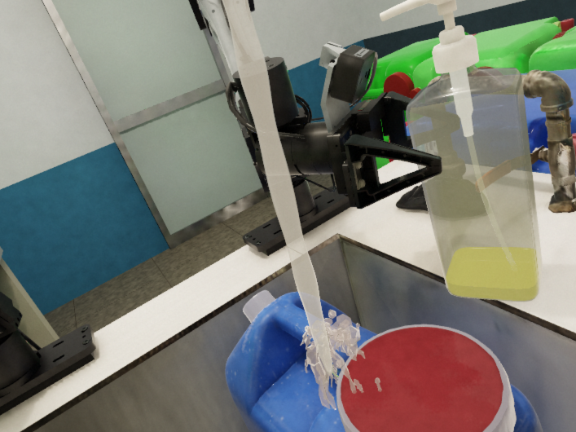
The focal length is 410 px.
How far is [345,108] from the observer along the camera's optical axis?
0.43 metres

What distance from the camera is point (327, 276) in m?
0.65

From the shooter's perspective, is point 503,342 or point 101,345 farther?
point 101,345

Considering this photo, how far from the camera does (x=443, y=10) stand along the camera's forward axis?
0.32 meters

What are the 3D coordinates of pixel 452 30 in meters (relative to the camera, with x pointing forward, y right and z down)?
(0.324, 0.130, -0.146)

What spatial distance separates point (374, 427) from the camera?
290mm

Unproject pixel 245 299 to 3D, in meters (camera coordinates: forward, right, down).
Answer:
(0.584, -0.060, 0.119)

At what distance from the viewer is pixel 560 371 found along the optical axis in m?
0.38

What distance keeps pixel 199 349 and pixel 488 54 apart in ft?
3.38

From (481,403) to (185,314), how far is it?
0.41 meters

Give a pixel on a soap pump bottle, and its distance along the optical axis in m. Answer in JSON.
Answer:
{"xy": [467, 205], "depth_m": 0.368}

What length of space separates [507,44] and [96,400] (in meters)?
1.20

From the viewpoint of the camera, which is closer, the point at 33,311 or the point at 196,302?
the point at 196,302

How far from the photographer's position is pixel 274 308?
458 millimetres

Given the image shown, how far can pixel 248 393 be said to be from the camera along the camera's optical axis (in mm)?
449

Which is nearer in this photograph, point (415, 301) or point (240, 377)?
point (240, 377)

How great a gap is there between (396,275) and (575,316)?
0.708 ft

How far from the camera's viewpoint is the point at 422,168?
14.31 inches
